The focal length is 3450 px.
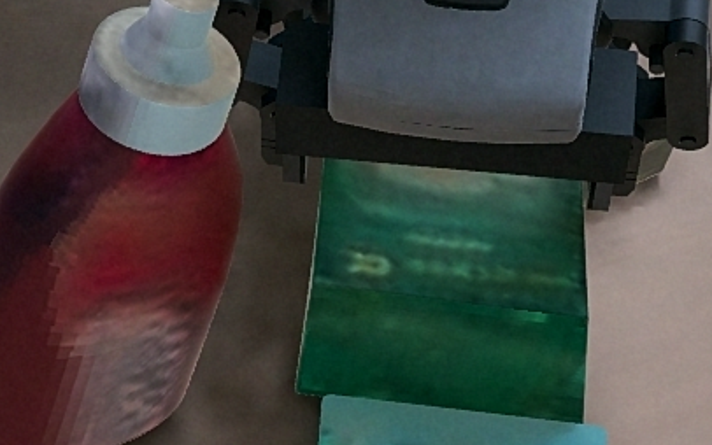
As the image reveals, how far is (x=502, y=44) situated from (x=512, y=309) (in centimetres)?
17.9

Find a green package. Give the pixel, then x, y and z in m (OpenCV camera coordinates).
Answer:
[425,340], at (0.020, 0.035, 1.017)

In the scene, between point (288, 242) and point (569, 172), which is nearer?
point (569, 172)

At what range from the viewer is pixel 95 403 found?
3.174ft

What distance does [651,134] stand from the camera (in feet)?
3.28

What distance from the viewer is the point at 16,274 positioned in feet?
3.05

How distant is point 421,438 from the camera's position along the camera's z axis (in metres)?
1.02

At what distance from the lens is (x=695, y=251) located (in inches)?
44.68

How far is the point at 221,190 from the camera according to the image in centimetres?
94.2

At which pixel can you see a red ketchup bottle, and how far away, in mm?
(78, 331), 941 mm

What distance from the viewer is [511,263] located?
1.02 m

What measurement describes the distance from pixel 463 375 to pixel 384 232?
4.9 centimetres

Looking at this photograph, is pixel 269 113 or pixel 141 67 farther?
pixel 269 113

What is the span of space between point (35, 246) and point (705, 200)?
0.31m

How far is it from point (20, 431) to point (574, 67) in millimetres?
214

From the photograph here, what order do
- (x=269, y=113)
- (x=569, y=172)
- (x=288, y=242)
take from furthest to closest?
(x=288, y=242) → (x=269, y=113) → (x=569, y=172)

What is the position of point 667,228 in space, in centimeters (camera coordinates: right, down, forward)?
(10.3, 0.2, 113.9)

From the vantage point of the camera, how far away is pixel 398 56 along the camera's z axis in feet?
2.76

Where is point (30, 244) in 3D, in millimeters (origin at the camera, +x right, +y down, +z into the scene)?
(-87, 6, 925)
